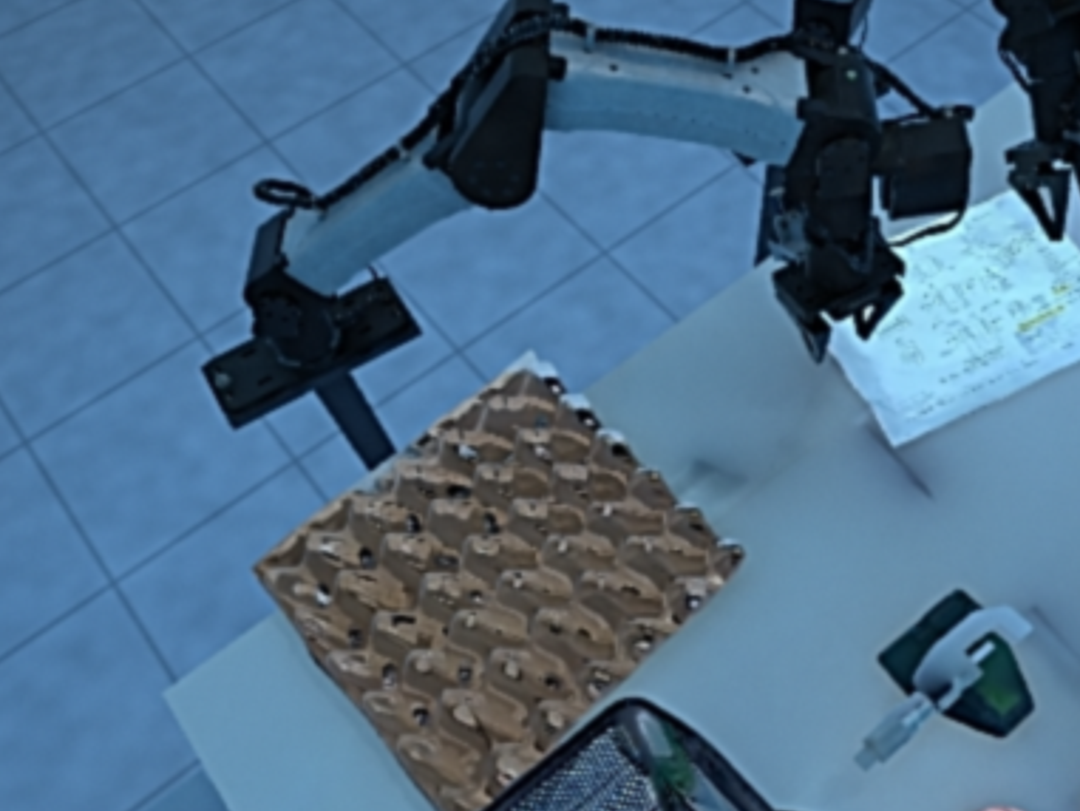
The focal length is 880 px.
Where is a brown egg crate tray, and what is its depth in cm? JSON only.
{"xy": [602, 565], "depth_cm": 80.1}
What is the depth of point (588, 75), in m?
0.58
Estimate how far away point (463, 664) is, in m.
0.75
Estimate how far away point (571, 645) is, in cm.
74.7
